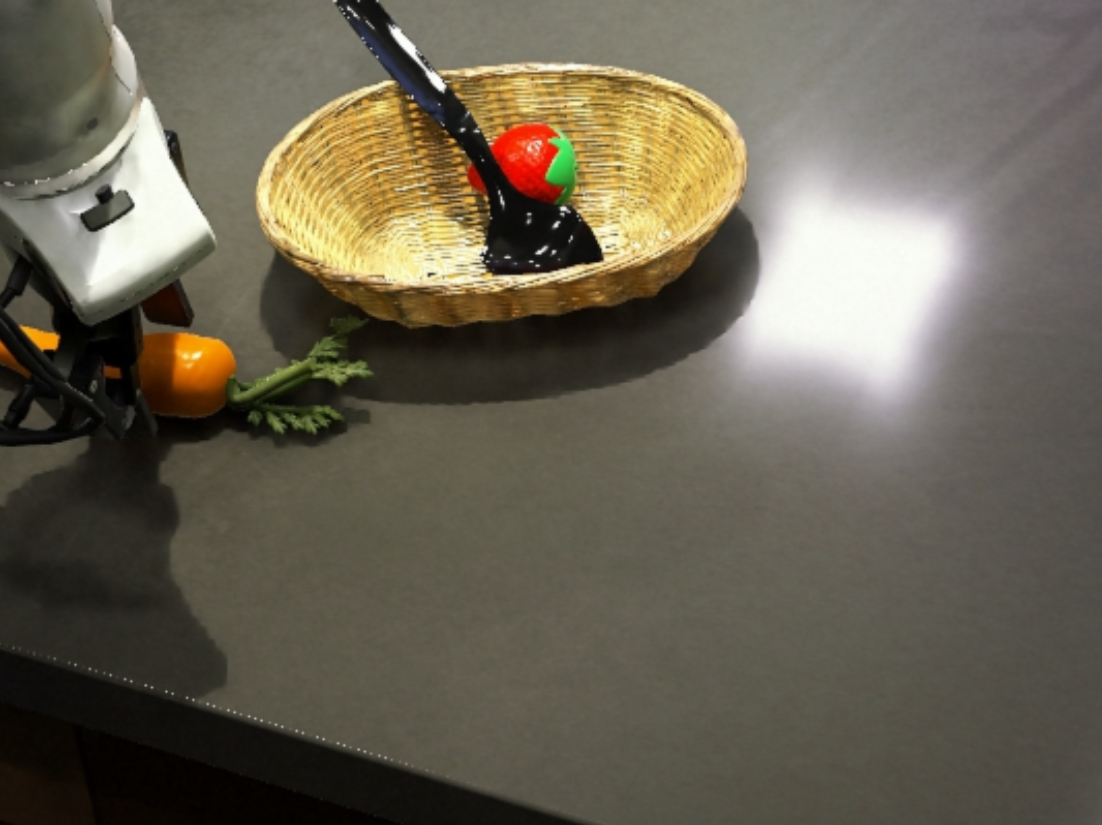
Input: For the log: distance between the black spoon at (544, 232) and the red strawberry at (530, 170)? No need to be exact. Write numbers in words.
Output: three centimetres
Input: What's the range from the camera to the orange carrot at (201, 389)? No need to be exact. Write numbers in words.
Output: one hundred seventy-four centimetres
Input: 1.5 centimetres wide hole, the red strawberry at (530, 170) pass or not
True or false?
Output: false
